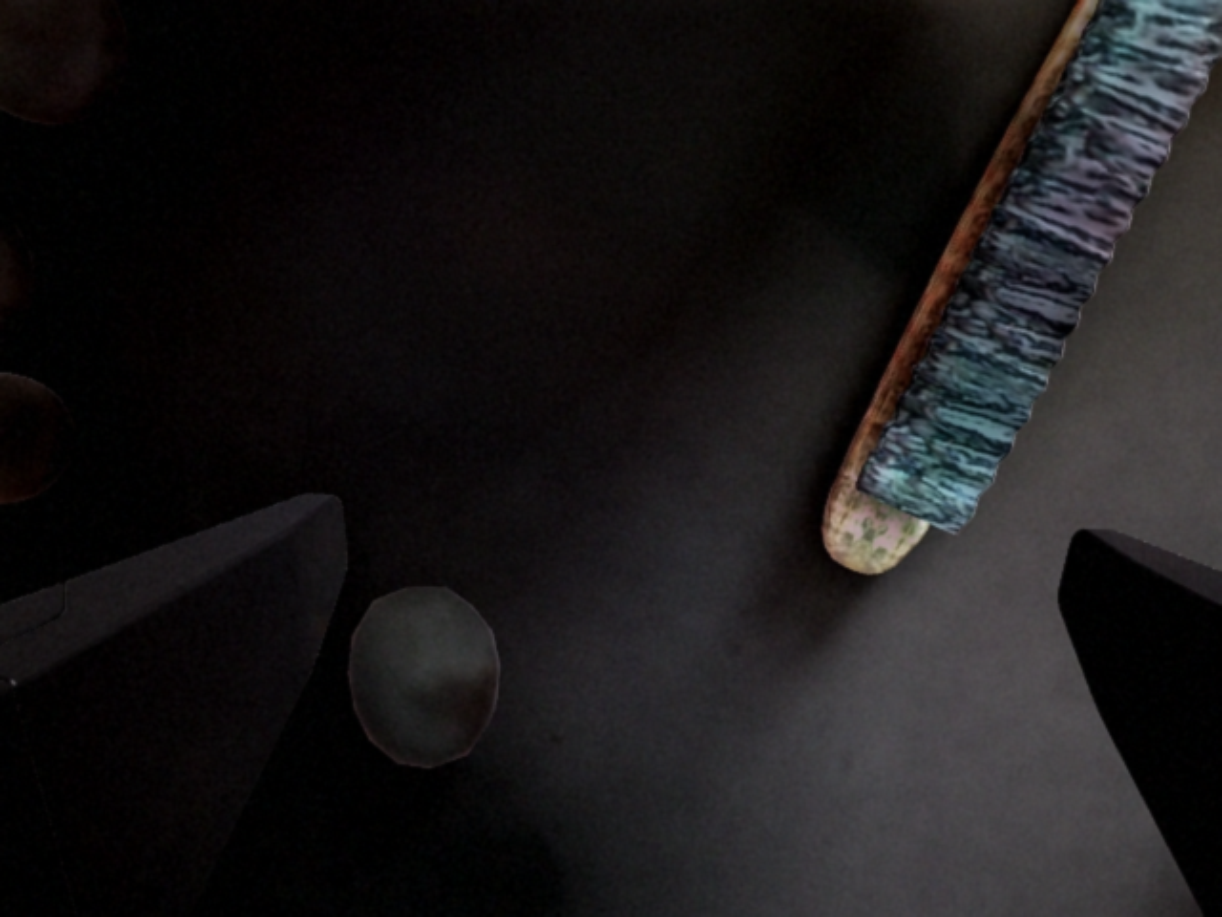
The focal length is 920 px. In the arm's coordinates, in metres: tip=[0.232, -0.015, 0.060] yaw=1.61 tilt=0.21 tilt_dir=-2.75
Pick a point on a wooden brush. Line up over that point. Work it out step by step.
Wooden brush: pixel (1014, 281)
Going straight down, the gripper lands at: (710, 412)
Error right in the image ≈ 0.056 m
Error up in the image ≈ 0.033 m
Image right, in the arm's axes = (cos(yaw), sin(yaw)) = (cos(1.61), sin(1.61)) = (-0.039, 0.999)
Image up, in the arm's axes = (-sin(yaw), cos(yaw)) = (-0.999, -0.039)
Move = error right × image right + error up × image up = 0.056 × (-0.039, 0.999) + 0.033 × (-0.999, -0.039) = (-0.035, 0.055) m
New position = tip + move = (0.232, -0.015) + (-0.035, 0.055) = (0.197, 0.040) m
Distance to move = √((-0.035)² + 0.055²) = 0.065 m
Lined up before the move (within 0.02 m)? 0.065 ≥ 0.02, so no
